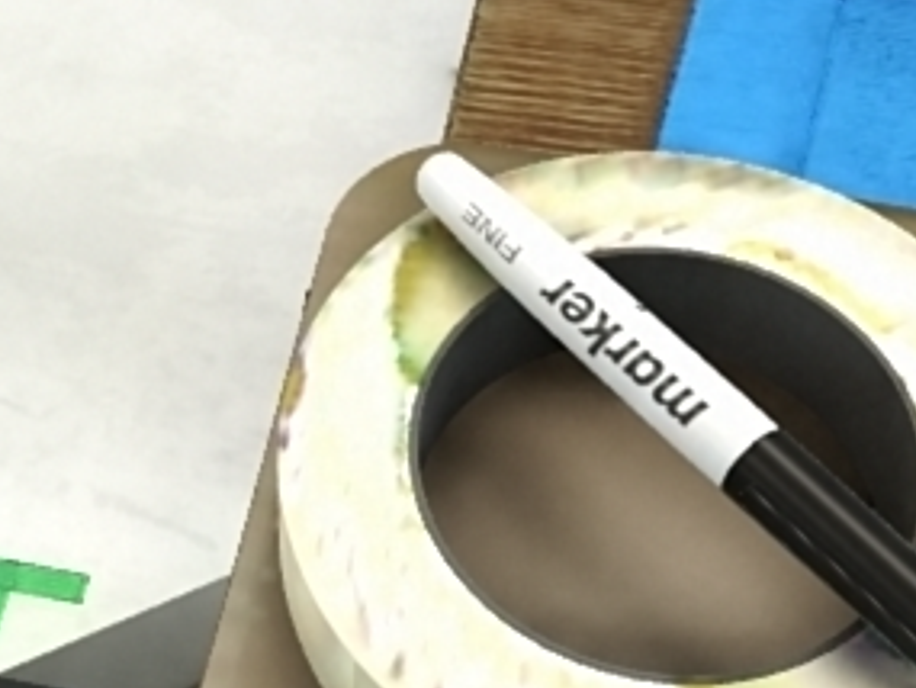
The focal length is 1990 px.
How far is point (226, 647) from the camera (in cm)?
30.7
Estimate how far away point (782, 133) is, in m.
0.52
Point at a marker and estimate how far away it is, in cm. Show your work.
Pixel: (448, 184)
Endpoints: (559, 340), (613, 280)
Apparent size = sqrt((613 - 559)^2 + (340 - 280)^2) = 81 px
Physical size ≈ 1.2 cm
Depth = focal length * physical size / apparent size = 1990 * 1.2 / 81 = 29.5 cm
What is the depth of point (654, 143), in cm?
52.6
